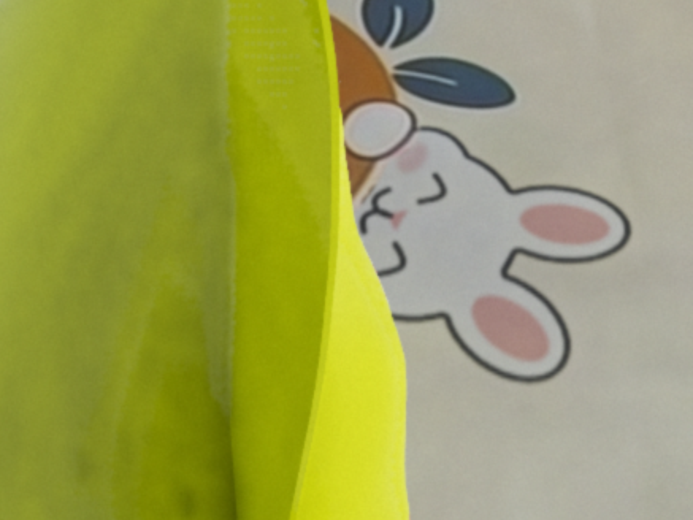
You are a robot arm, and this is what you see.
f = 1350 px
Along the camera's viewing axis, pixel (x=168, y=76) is 3in out.
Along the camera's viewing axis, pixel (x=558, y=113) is 18in out.
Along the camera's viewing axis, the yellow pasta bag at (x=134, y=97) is 3in out.
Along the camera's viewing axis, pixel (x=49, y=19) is 3in out.
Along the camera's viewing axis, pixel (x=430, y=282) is 17in out.
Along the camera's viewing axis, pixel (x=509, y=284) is 16in out.
